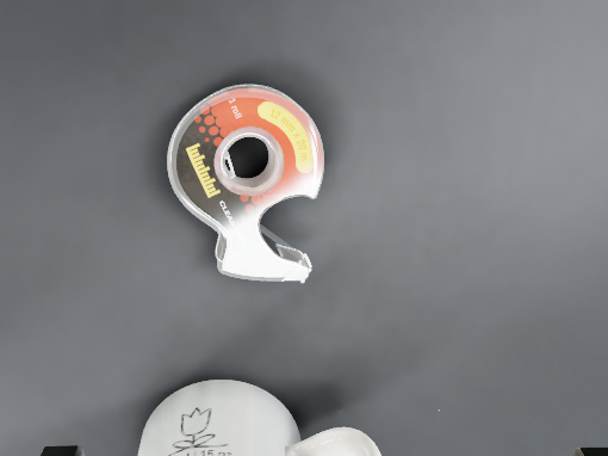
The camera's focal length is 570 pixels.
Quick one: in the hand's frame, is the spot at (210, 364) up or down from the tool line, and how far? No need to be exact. Down 10 cm
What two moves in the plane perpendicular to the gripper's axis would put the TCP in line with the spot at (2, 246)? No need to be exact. Left 14 cm, then down 3 cm
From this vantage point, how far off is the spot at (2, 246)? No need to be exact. Approximately 27 cm
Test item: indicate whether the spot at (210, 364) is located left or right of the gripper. Left
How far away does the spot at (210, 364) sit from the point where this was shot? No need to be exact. Approximately 29 cm
